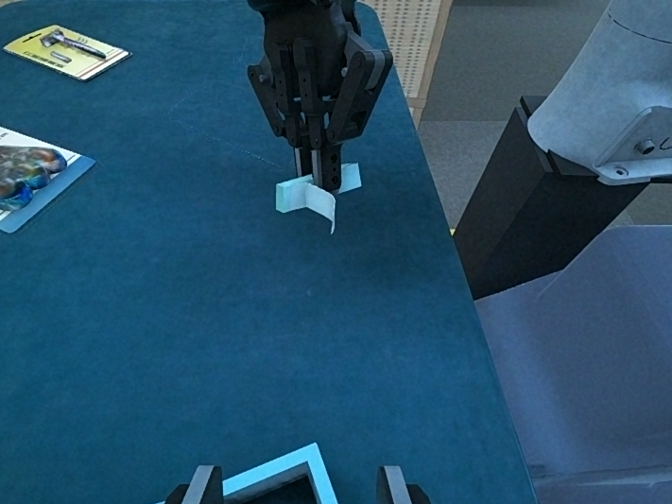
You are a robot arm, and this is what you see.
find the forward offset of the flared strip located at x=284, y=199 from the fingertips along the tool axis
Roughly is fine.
roughly 0.18 metres
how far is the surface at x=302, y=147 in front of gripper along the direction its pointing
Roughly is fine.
roughly 0.20 metres
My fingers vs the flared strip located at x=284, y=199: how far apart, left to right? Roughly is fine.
left by 0.02 metres
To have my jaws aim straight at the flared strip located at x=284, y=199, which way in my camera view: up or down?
up
